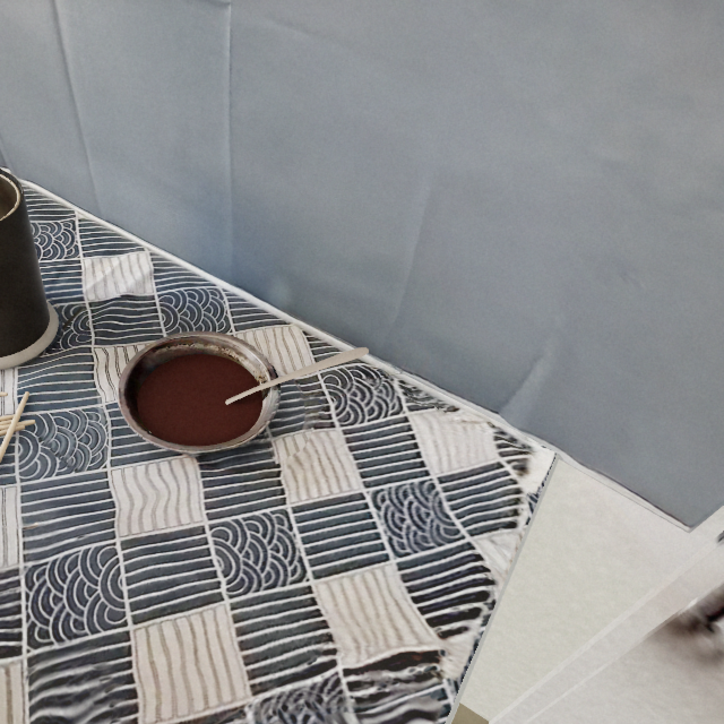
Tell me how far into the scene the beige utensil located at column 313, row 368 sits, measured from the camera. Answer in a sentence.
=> The camera is separated from the beige utensil located at column 313, row 368 by 25.4 inches.
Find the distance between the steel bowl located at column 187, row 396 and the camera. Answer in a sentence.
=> The steel bowl located at column 187, row 396 lies at roughly 25.2 inches from the camera.
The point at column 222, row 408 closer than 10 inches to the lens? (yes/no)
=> no
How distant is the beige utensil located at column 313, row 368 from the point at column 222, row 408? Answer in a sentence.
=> The direct distance between the point at column 222, row 408 and the beige utensil located at column 313, row 368 works out to 3.9 inches.
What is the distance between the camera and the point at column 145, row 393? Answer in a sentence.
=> The depth at the point at column 145, row 393 is 24.9 inches.
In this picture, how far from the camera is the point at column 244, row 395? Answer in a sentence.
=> From where the picture was taken, the point at column 244, row 395 is about 25.3 inches away.
